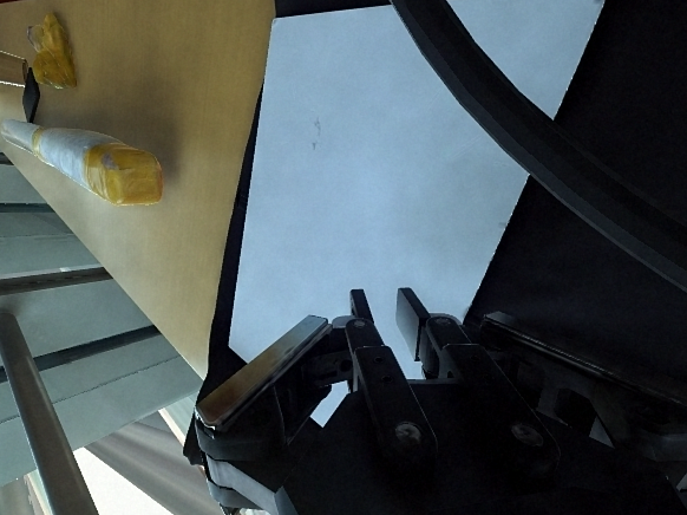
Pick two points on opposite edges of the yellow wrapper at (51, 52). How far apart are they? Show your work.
Real size ≈ 13.4 cm
Edge pixels: (46, 15), (56, 88)
Size in pixels = √((56 − 46)² + (88 − 15)²) = 74 px
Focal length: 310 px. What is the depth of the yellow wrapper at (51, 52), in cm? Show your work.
Depth = focal length × real size / size in pixels = 310 × 13.4 / 74 = 56.1 cm
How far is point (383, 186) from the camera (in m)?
0.20
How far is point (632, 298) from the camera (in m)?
0.13
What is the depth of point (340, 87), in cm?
20.5
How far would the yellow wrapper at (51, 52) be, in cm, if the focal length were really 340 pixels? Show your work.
Depth = focal length × real size / size in pixels = 340 × 13.4 / 74 = 61.6 cm
